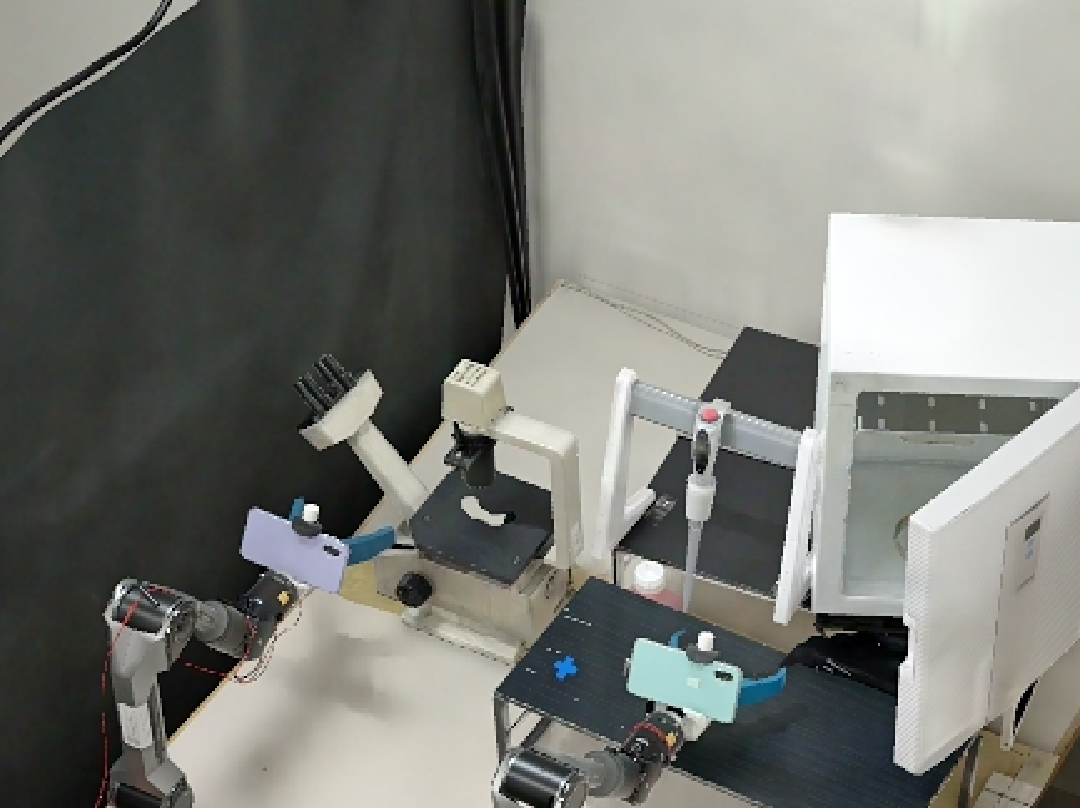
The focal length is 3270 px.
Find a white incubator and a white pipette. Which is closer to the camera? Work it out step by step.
White incubator: at (1003, 492), depth: about 389.0 cm
White pipette: at (697, 509), depth: about 433.3 cm
Depths: 389.0 < 433.3
Closer to the camera: white incubator
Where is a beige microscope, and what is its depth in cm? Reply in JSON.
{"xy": [460, 579], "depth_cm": 454.0}
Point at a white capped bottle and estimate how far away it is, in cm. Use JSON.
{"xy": [654, 574], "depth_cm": 441.2}
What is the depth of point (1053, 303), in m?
4.14
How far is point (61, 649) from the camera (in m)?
4.38
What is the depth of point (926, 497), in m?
4.44
